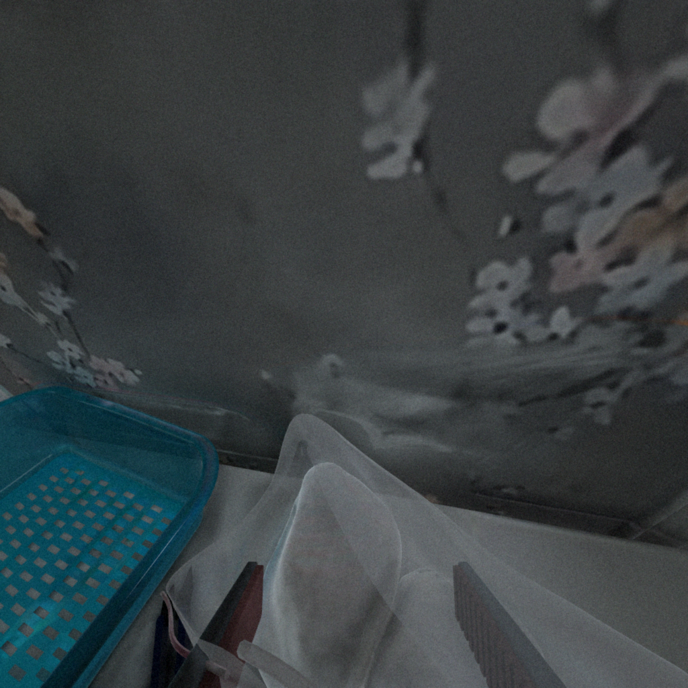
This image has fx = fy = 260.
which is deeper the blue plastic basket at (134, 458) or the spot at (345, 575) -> In this photo, of the blue plastic basket at (134, 458) and the spot at (345, 575), the more distant one is the blue plastic basket at (134, 458).
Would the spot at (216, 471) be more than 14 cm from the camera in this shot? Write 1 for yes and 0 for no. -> 1
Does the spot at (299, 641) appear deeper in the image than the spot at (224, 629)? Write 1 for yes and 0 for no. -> 1
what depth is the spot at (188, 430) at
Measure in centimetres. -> Judging by eye, the spot at (188, 430) is 24.4 cm from the camera.
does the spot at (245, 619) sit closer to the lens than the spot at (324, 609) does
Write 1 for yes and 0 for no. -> 1
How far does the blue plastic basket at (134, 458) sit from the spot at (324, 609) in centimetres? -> The estimated distance from the blue plastic basket at (134, 458) to the spot at (324, 609) is 26.0 cm.
